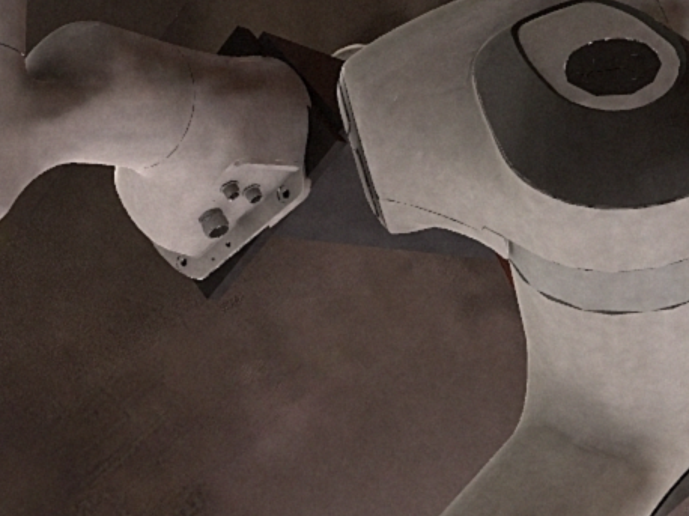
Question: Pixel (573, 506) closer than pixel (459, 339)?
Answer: Yes

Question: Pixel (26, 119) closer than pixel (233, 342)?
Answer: Yes

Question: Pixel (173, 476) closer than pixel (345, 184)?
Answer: No

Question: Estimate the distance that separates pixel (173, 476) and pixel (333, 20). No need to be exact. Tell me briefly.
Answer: Close to 0.9 m.

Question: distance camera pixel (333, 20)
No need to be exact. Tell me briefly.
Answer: Pixel (333, 20) sits about 2.0 m away.

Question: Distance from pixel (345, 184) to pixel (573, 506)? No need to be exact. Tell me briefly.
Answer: Approximately 0.7 m.

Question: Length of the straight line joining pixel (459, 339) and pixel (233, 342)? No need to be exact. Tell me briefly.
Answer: About 0.5 m apart.

